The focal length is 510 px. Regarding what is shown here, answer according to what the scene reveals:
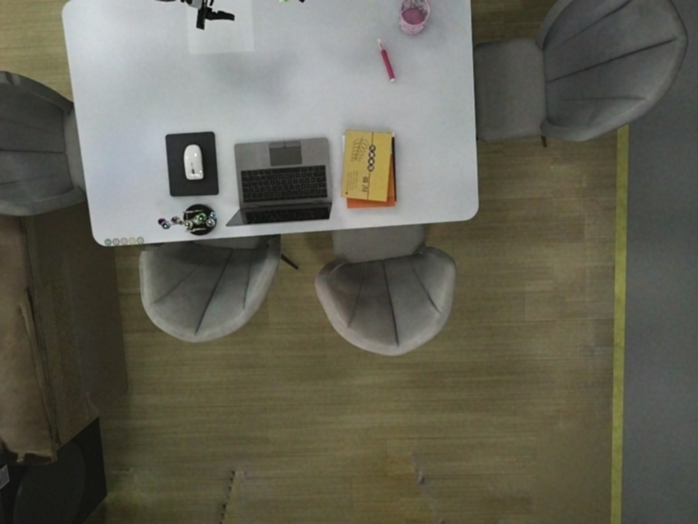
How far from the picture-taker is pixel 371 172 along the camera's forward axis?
1547 millimetres

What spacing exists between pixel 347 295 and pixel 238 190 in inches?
19.49

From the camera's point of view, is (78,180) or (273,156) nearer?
(273,156)

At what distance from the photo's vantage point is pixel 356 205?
158.9cm

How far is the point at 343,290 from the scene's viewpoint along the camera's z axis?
1.73m

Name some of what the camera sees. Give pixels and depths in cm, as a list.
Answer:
- yellow thick book [369,164]: 154.3 cm
- pink pen holder [413,15]: 153.6 cm
- chair [377,313]: 165.5 cm

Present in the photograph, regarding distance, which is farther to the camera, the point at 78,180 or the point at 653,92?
the point at 78,180

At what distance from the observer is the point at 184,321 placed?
1.58 metres

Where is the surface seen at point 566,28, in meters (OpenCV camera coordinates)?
(0.708, -0.761, 1.665)

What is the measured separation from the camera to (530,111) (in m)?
1.84

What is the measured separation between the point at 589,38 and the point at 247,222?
1.22 meters

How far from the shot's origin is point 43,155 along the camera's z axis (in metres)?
1.84

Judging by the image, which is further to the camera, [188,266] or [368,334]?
[188,266]

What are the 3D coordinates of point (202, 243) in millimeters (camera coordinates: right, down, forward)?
(-560, -71, 1945)

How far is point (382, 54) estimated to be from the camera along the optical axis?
154.6 centimetres

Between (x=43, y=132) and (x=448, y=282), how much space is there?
60.00 inches

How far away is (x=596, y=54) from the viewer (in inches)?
63.48

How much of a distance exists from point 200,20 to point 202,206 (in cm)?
55.2
